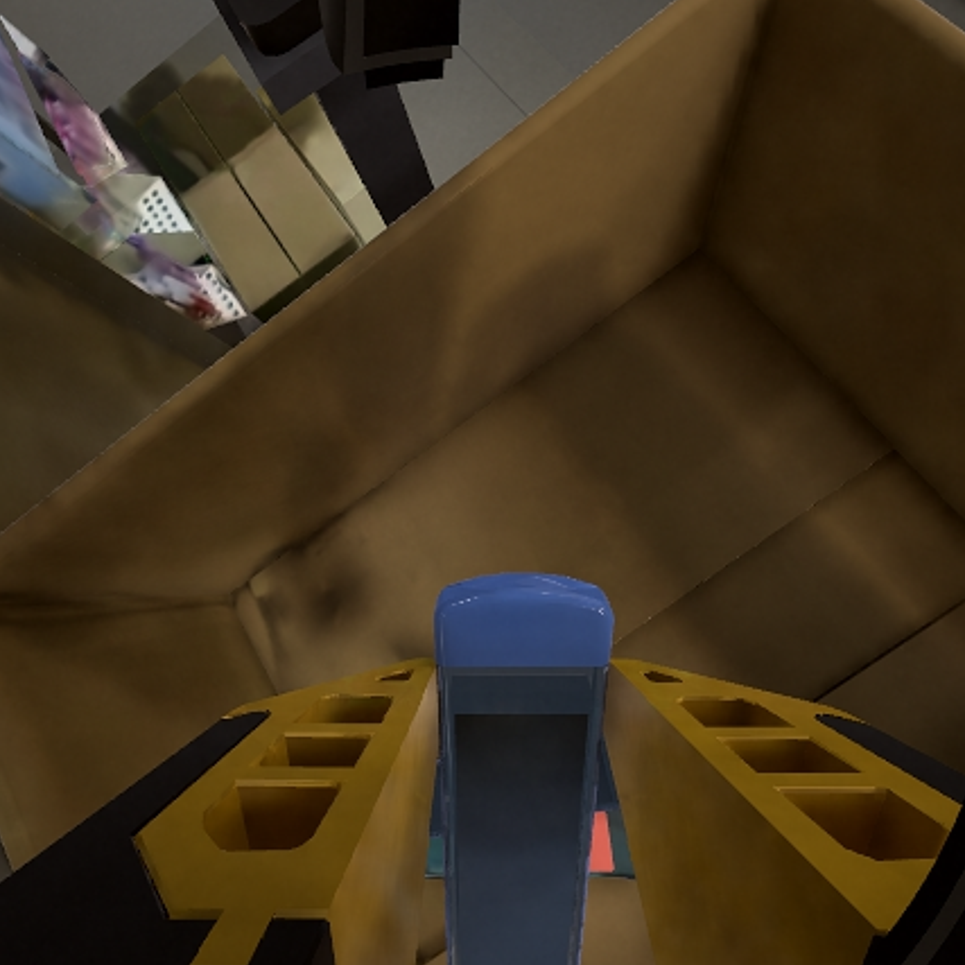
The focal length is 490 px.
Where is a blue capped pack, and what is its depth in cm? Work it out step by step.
Pixel: (532, 846)
Endpoints: (443, 836), (592, 836)
Size in pixels = 592 - 443 = 149 px
True size ≈ 3.0 cm
Depth = focal length × true size / size in pixels = 490 × 3.0 / 149 = 9.9 cm
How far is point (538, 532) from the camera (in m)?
0.258
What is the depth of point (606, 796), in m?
0.212
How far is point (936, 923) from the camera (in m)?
0.011
